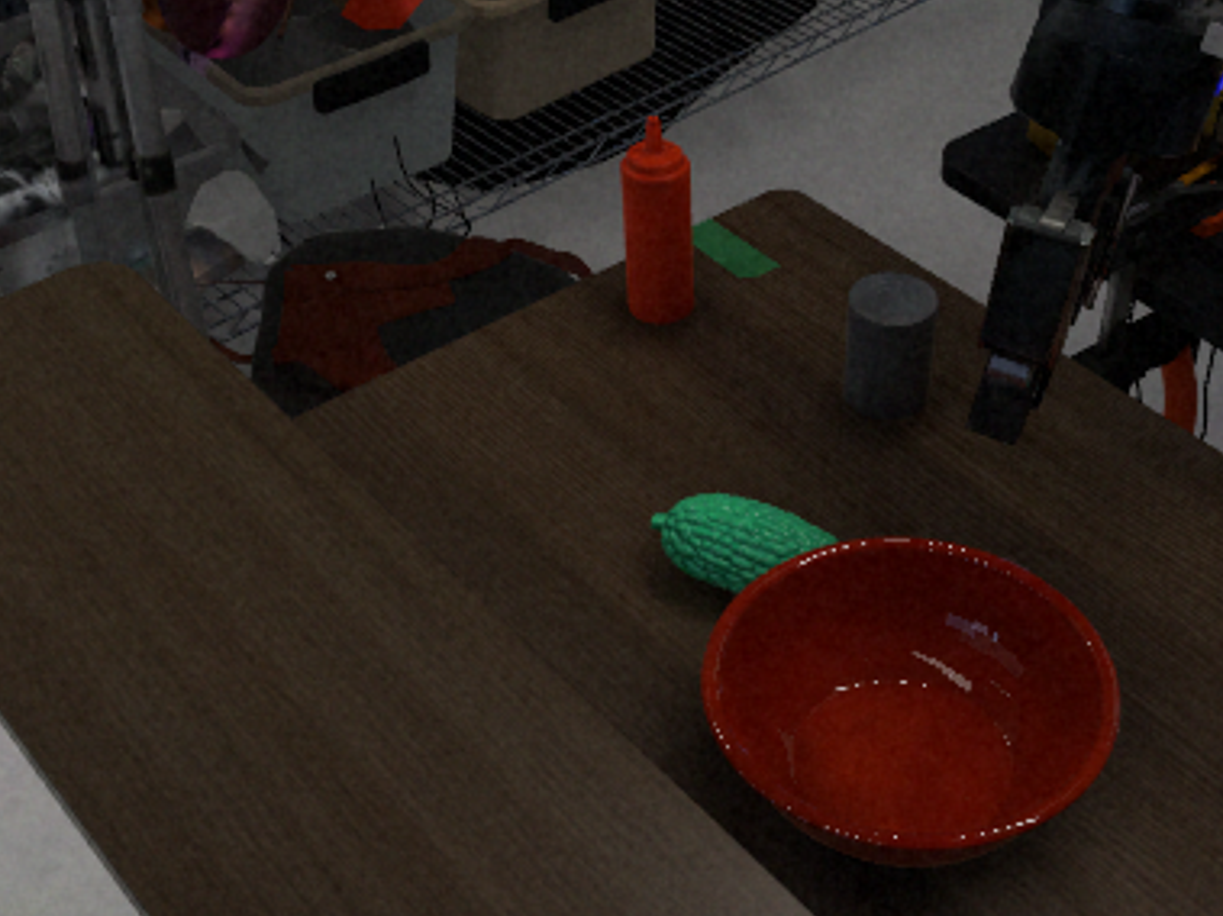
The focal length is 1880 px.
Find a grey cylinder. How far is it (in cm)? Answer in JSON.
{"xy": [892, 304], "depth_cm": 89.2}
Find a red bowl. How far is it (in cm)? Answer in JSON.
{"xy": [963, 714], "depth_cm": 77.4}
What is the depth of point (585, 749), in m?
0.60
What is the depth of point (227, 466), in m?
0.71
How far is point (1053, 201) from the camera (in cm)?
69.6
